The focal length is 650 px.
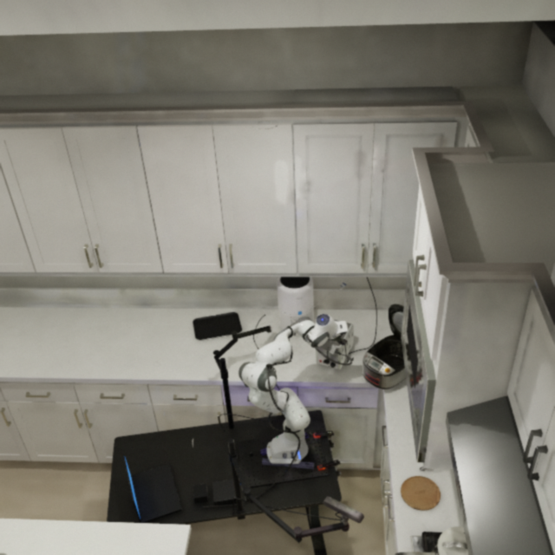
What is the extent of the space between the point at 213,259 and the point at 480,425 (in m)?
1.850

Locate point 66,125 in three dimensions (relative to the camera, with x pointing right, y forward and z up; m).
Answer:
(-1.055, 3.264, 0.760)

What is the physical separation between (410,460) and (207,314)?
5.402 feet

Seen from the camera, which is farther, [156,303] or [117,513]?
[156,303]

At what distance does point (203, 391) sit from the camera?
3884 millimetres

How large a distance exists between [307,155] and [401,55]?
0.686 metres

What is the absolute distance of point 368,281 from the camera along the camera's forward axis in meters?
4.123

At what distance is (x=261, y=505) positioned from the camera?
2.812 meters

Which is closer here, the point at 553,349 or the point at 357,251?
the point at 553,349

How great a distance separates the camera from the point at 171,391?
12.804 ft

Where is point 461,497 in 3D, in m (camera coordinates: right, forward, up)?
(0.607, 2.154, -0.725)

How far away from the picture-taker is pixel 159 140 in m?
3.268

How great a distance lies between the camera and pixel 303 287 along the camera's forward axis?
386.8 cm

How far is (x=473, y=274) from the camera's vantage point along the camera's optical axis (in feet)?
6.596

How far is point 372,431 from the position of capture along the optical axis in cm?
400.1

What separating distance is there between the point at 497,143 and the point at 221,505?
7.229 feet

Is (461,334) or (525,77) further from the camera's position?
(525,77)
